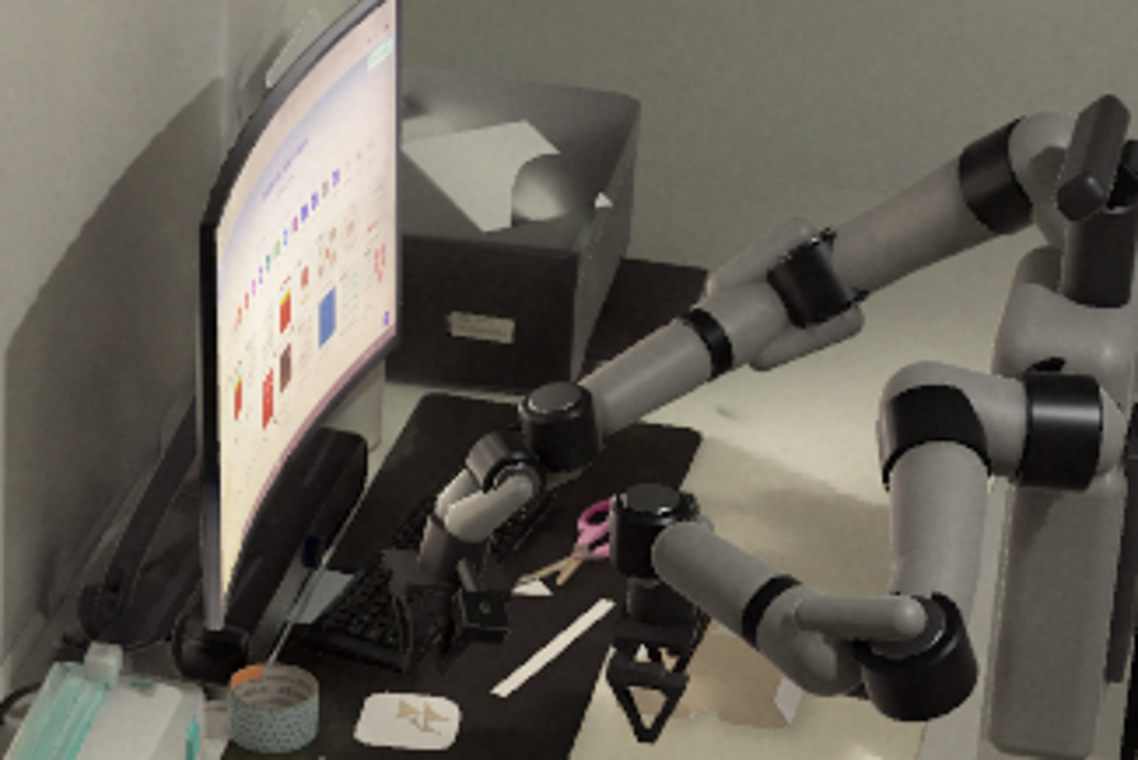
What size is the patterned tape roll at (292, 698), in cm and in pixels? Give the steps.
Physical size ≈ 7.7 cm
Edges: (227, 707), (317, 707)
Apparent size = 317 − 227 = 90 px
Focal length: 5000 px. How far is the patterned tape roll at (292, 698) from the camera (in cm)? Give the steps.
Depth = focal length × physical size ÷ apparent size = 5000 × 7.7 ÷ 90 = 427.8 cm
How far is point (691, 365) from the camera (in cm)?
434.7
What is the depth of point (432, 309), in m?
4.879
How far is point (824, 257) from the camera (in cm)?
437.6
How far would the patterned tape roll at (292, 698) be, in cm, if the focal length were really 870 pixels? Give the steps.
Depth = focal length × physical size ÷ apparent size = 870 × 7.7 ÷ 90 = 74.4 cm
